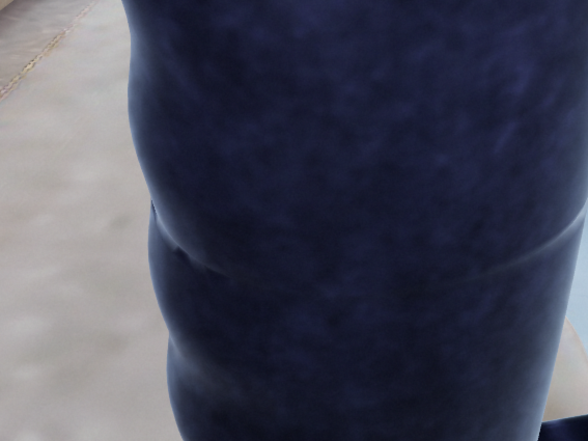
<question>Tell me the distance between the camera and the surface at <356, 244>.</question>
<answer>Approximately 117 mm</answer>
<question>please estimate depth for the surface at <28, 82></question>
<answer>Approximately 703 mm</answer>
<question>What's the distance to the surface at <63, 196> from the camera position?</question>
<answer>Approximately 550 mm</answer>
<question>Depth ordering question: the surface at <322, 70> in front of the surface at <522, 413> relative to the camera? Return a boolean.</question>
<answer>True</answer>
<question>I want to know how far the surface at <29, 33> is from the camera.</question>
<answer>Approximately 801 mm</answer>
